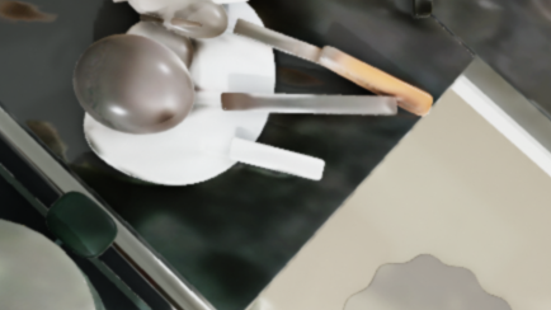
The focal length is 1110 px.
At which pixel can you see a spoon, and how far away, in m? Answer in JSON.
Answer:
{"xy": [208, 18], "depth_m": 0.960}

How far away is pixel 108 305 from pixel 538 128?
1.400ft

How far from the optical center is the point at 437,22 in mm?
1002

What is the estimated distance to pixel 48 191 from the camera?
40.12 inches

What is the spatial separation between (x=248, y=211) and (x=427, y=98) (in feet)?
0.613

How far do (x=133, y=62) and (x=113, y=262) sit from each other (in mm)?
197

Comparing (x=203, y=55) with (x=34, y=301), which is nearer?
(x=34, y=301)

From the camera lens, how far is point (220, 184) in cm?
96.2

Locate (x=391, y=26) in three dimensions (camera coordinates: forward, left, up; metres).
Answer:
(0.998, -0.105, 0.116)

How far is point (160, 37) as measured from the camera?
3.151ft

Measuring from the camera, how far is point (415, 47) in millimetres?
995

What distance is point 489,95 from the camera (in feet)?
3.501

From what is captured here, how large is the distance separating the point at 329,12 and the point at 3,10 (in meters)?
0.285

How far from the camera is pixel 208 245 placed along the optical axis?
95.1cm

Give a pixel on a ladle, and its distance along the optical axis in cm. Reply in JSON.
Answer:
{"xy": [130, 87], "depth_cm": 91.1}

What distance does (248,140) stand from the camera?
0.957 meters

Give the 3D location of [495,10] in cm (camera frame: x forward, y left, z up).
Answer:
(100.6, -20.1, 13.2)

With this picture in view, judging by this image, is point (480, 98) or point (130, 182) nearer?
point (130, 182)

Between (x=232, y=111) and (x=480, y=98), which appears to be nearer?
(x=232, y=111)
